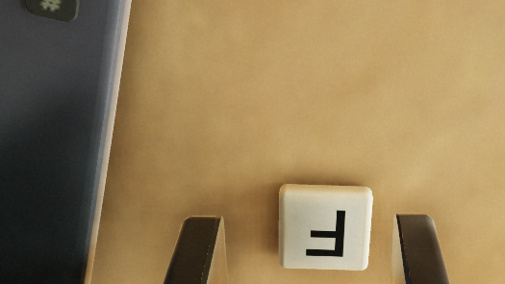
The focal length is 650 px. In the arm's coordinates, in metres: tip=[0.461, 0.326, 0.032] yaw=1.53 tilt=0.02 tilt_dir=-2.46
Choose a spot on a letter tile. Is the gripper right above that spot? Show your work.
Letter tile: at (316, 220)
Spot straight below the gripper: (311, 229)
Error right in the picture ≈ 0.001 m
Error up in the picture ≈ 0.002 m
Picture right, in the arm's axes = (cos(yaw), sin(yaw)) = (cos(1.53), sin(1.53)) = (0.041, 0.999)
Picture up, in the arm's axes = (-sin(yaw), cos(yaw)) = (-0.999, 0.041)
Move = error right * picture right + error up * picture up = 0.001 * (0.041, 0.999) + 0.002 * (-0.999, 0.041) = (-0.002, 0.001) m
Target = tip + move = (0.461, 0.326) + (-0.002, 0.001) = (0.459, 0.327) m
Distance to move = sqrt((-0.002)^2 + 0.001^2) = 0.002 m
Lined up (within 0.02 m)? 0.002 < 0.02, so yes
